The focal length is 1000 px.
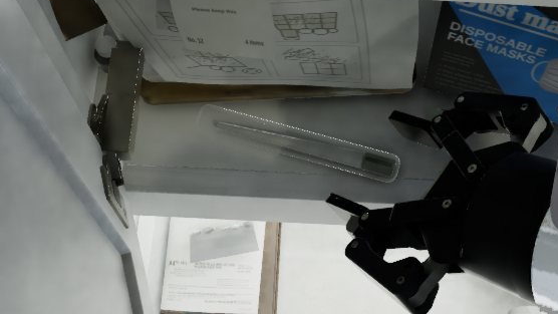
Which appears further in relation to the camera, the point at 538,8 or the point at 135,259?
the point at 135,259

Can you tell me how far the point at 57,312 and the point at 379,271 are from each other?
21.4 centimetres

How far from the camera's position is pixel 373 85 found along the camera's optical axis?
2.200ft

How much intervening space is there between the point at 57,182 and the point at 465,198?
222 mm

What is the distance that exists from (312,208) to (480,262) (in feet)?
0.623

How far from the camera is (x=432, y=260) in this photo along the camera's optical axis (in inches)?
21.56

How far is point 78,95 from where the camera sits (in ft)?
1.826

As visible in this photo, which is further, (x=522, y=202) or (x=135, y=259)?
(x=135, y=259)

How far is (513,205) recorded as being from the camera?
495 millimetres

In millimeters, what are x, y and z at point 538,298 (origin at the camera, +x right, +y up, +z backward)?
(125, -69, -477)

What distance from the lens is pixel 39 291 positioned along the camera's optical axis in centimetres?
36.8

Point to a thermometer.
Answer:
[323, 155]

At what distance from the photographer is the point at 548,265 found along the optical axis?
464mm

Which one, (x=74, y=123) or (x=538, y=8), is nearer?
(x=74, y=123)

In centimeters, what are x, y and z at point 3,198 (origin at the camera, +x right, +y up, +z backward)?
(-9.3, -1.4, -34.8)

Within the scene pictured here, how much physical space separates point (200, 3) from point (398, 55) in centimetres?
14.3

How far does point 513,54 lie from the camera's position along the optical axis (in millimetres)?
610

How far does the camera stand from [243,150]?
0.683 meters
